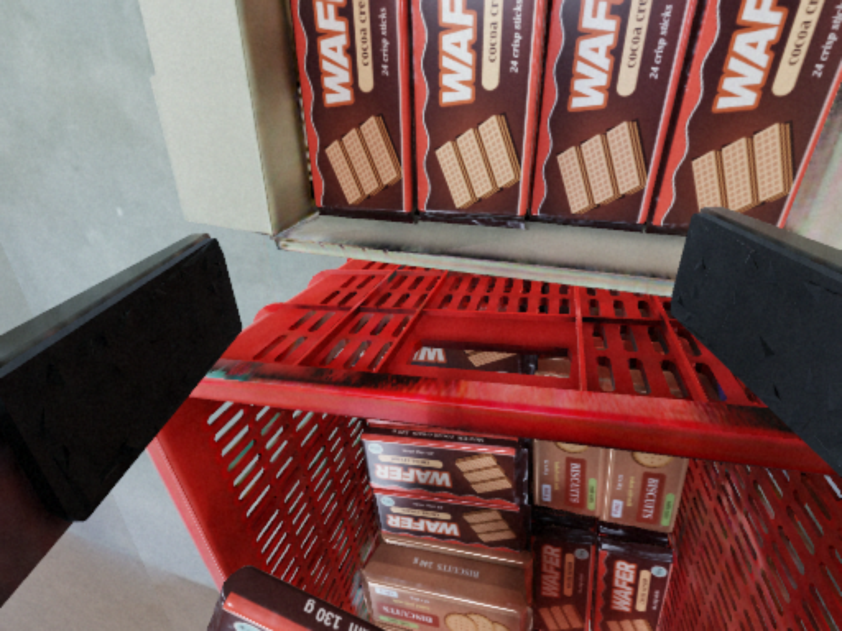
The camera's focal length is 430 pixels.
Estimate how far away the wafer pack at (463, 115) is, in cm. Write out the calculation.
Actual size ≈ 8.5 cm
Endpoints: (414, 115), (535, 115)
Size in pixels = 535 - 414 = 121 px
Distance = focal length · actual size / size in pixels = 430 · 8.5 / 121 = 30.2 cm
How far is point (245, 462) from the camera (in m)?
0.34
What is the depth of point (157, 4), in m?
0.29
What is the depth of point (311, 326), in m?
0.30
